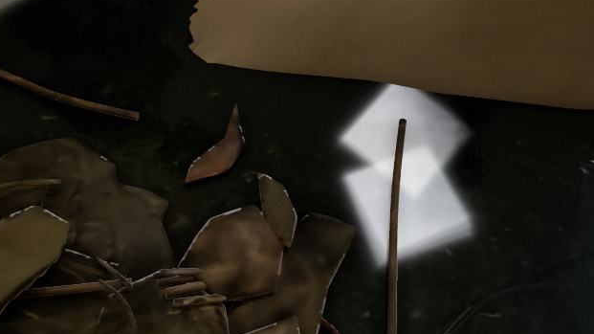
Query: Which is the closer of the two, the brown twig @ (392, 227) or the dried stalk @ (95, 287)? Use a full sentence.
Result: Of the brown twig @ (392, 227) and the dried stalk @ (95, 287), the camera is closer to the dried stalk.
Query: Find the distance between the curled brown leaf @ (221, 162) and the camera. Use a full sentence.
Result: The camera sees the curled brown leaf @ (221, 162) at a depth of 11.5 inches.
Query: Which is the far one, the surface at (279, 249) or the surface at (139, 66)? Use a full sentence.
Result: As for the surface at (279, 249) and the surface at (139, 66), the farther away is the surface at (139, 66).
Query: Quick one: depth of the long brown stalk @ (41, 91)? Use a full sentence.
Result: The estimated depth of the long brown stalk @ (41, 91) from the camera is 11.9 inches.
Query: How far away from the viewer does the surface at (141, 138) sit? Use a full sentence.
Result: The range from the camera to the surface at (141, 138) is 11.9 inches.
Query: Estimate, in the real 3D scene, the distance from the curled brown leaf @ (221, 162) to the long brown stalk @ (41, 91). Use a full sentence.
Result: As the crow flies, the curled brown leaf @ (221, 162) to the long brown stalk @ (41, 91) is 4.3 inches.
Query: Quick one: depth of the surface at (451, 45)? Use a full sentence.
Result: From the viewpoint of this photo, the surface at (451, 45) is 12.5 inches away.
